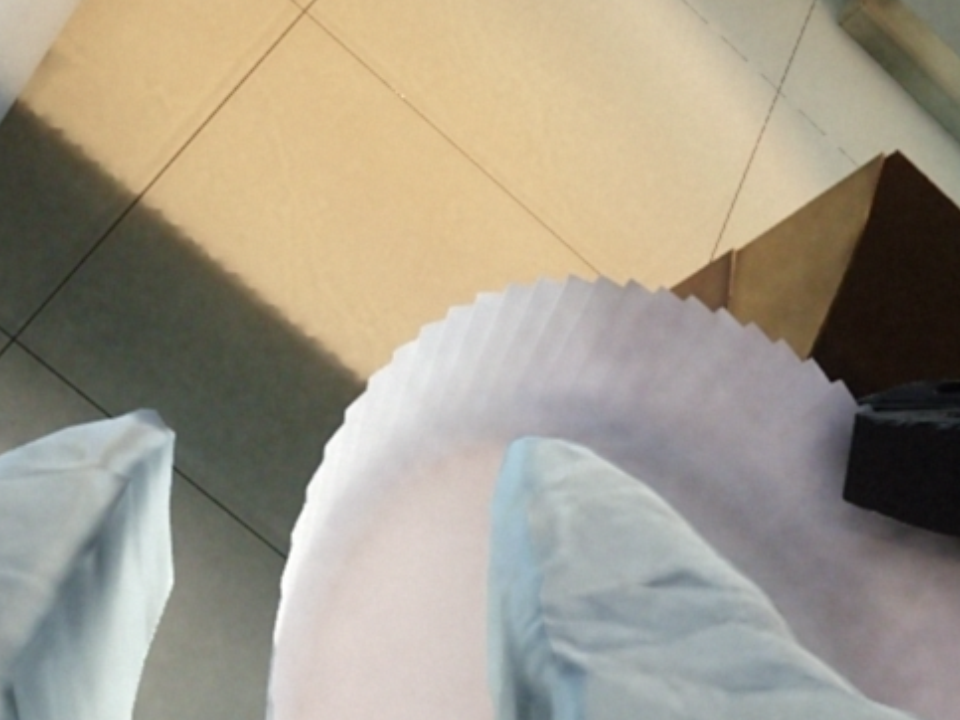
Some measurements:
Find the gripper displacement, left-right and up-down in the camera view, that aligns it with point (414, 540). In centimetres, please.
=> 0.6 cm right and 3.1 cm down
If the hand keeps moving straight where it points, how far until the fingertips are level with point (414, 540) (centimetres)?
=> 5.2 cm
